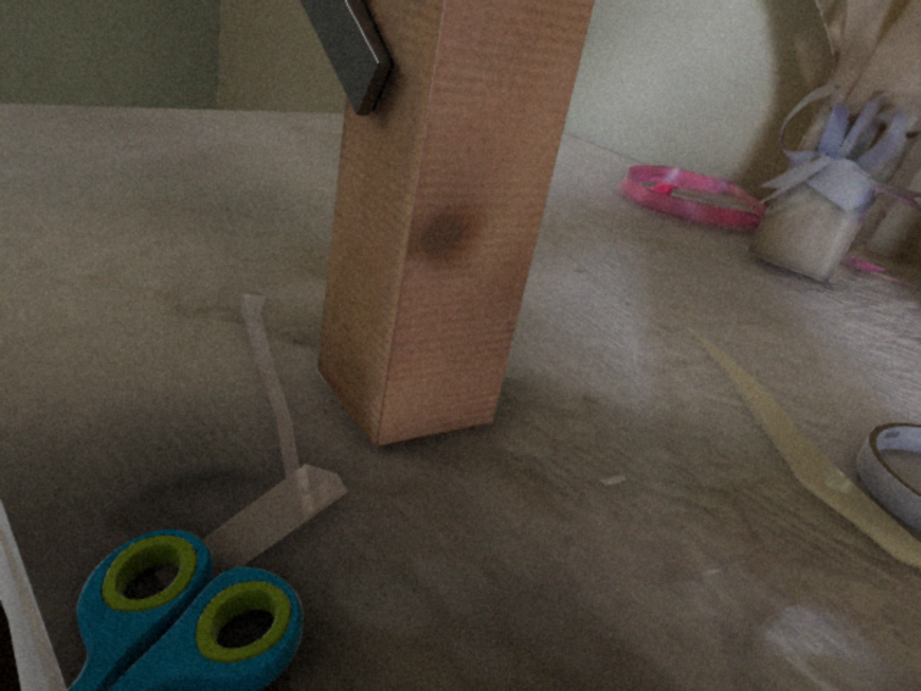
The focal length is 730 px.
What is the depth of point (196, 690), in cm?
17.1
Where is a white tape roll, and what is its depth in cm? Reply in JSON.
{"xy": [867, 464], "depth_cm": 31.6}
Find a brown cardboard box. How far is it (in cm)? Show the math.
Pixel: (397, 356)
Edge pixels: (335, 193), (538, 235)
Size in the image = √((538 - 335)² + (235 - 193)²) = 207 px
True size ≈ 7.7 cm
Distance = focal length × true size / size in the image = 730 × 7.7 / 207 = 27.2 cm
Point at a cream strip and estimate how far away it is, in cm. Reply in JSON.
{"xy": [887, 529], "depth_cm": 28.6}
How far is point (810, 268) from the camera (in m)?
0.575
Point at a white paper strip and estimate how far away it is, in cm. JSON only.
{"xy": [289, 495], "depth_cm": 23.7}
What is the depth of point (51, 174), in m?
0.468
